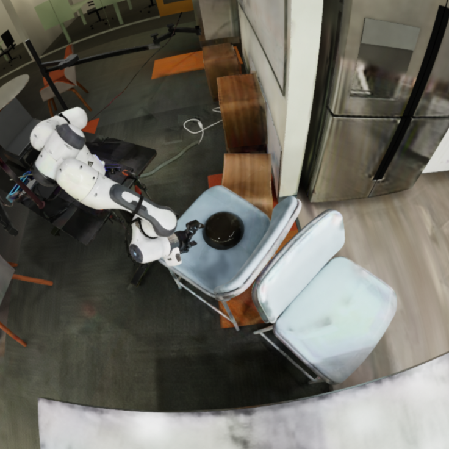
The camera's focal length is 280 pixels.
Query: Edge to edge, how wide is the wooden stool at column 234, row 98? In feet, please.
Result: About 1.1ft.
Query: How far does the pale blue chair at column 343, row 310 lie from the point of view of this shot? In feet, please.
Result: Estimated at 3.4ft.
Query: Give me the range from the camera to the wooden stool at column 234, row 98. In feet, please.
Result: About 6.4ft from the camera.
Query: Tell me how far it is between the wooden stool at column 234, row 98 and the pale blue chair at column 343, row 310. In feet, please.
Result: Somewhere around 5.4ft.
